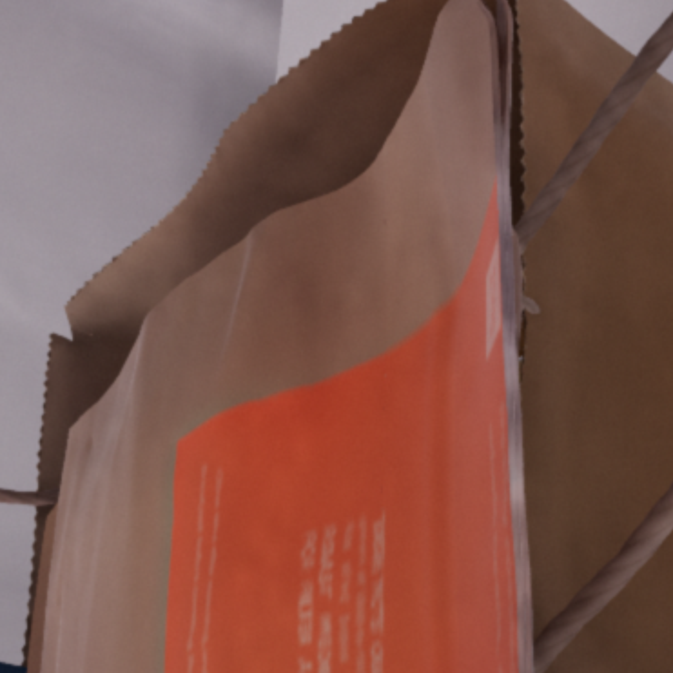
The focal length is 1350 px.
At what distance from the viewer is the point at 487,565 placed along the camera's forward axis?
12.3 cm

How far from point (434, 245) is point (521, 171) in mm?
158

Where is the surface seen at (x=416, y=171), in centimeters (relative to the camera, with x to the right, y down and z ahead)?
(1.0, -2.0, 16.2)

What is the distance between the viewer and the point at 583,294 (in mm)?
227

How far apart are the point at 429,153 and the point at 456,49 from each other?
0.59 inches

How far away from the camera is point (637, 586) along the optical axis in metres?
0.216

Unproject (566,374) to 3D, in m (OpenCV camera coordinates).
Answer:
(0.037, 0.006, 0.217)

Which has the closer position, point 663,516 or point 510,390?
point 510,390

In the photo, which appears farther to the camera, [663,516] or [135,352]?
[135,352]

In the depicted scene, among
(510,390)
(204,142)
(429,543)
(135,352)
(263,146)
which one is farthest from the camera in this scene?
(204,142)

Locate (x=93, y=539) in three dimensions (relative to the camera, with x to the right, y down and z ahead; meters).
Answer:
(-0.038, 0.032, 0.209)

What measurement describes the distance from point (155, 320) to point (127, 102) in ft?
2.074

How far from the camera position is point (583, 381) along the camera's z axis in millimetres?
220

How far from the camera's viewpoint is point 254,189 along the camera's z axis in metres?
0.300

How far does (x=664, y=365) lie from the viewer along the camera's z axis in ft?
0.768

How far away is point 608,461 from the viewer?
21.9 centimetres

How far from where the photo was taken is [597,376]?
22.3cm

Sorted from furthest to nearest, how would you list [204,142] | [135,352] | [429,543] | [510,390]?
[204,142] > [135,352] > [429,543] > [510,390]

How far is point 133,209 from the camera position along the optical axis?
799mm

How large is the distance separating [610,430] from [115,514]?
8.2cm

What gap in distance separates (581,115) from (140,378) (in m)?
0.095

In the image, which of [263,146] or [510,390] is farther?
[263,146]

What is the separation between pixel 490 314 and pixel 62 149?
66.9 cm
